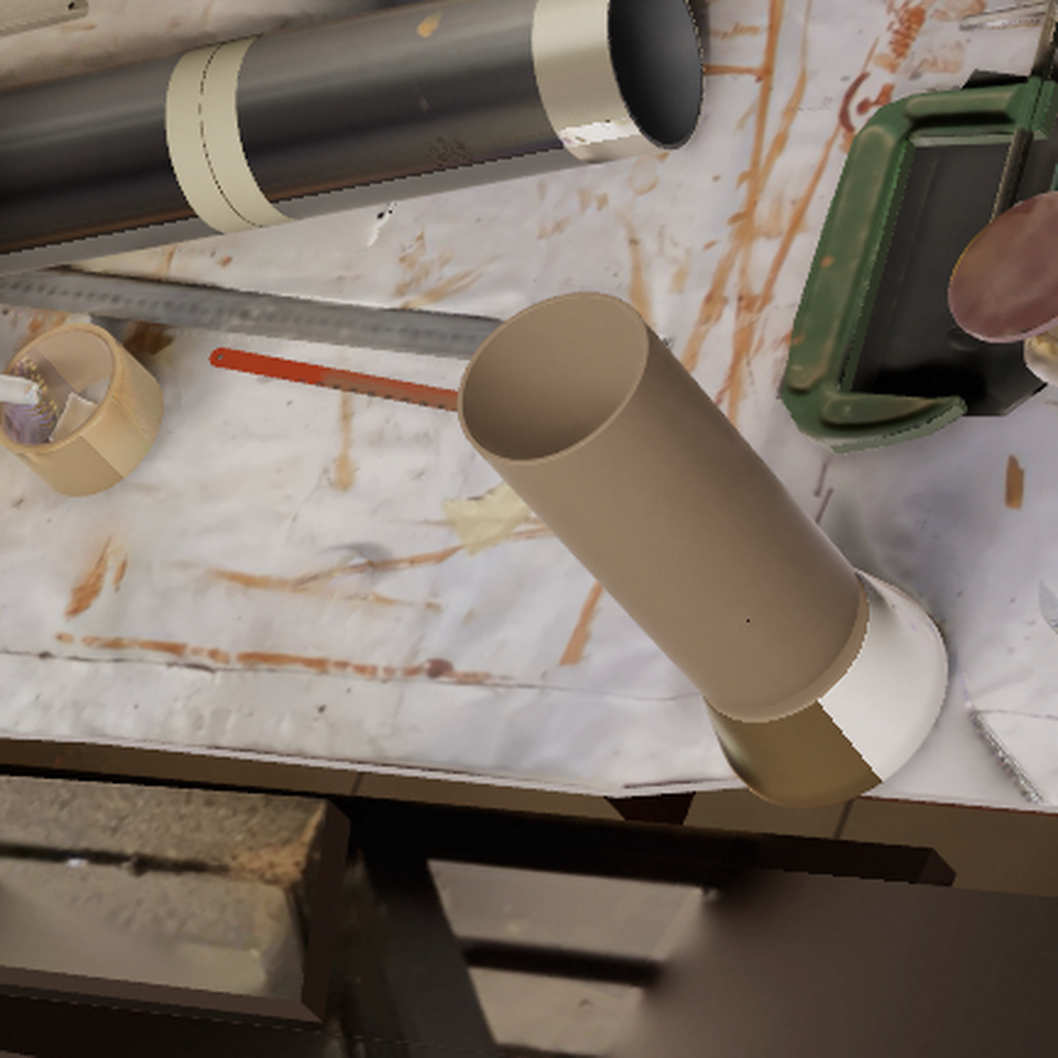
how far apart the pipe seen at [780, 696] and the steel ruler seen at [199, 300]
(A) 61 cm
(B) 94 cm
A
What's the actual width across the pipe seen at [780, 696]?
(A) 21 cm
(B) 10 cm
B
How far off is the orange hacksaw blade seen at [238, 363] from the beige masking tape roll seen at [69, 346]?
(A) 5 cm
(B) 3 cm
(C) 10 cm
C
